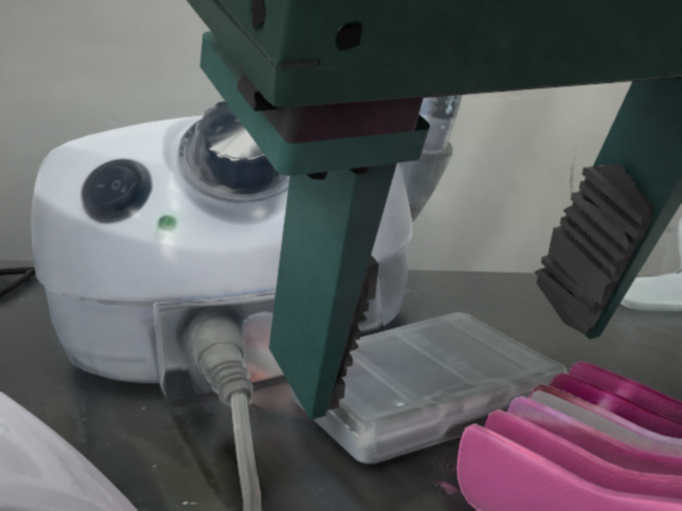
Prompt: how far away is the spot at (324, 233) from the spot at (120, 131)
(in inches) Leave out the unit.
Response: 5.4

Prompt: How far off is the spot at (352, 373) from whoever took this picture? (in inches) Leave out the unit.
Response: 8.5

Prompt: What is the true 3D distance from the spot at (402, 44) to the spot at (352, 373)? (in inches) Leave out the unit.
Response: 4.7

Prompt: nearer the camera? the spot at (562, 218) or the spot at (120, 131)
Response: spot at (562, 218)

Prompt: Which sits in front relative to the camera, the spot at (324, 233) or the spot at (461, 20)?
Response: spot at (461, 20)

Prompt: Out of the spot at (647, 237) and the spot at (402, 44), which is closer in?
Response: spot at (402, 44)

